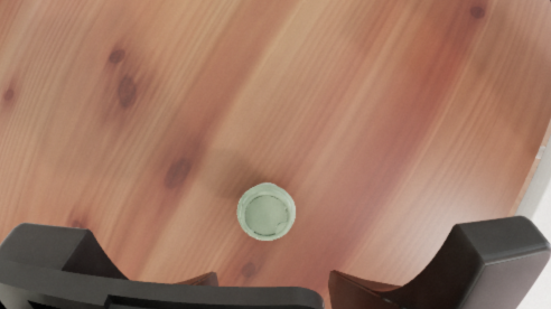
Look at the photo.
Along the approach direction, how far must the gripper still advance to reach the spot at pixel (246,204)? (Unit: meters)
Answer:
Approx. 0.05 metres.
How far forward, along the gripper's axis, is the spot at pixel (285,198) from the tips of the jaws? (Unit: meters)
Answer:
Approx. 0.05 metres.
Robot, how far up or down in your own frame do you need to shift to line up with the spot at pixel (246,204)? (Unit: meters)
Answer:
Up: 0.01 metres.
In which lateral direction, left or right, does the spot at pixel (246,204) sit relative to the gripper?
Answer:
Left.
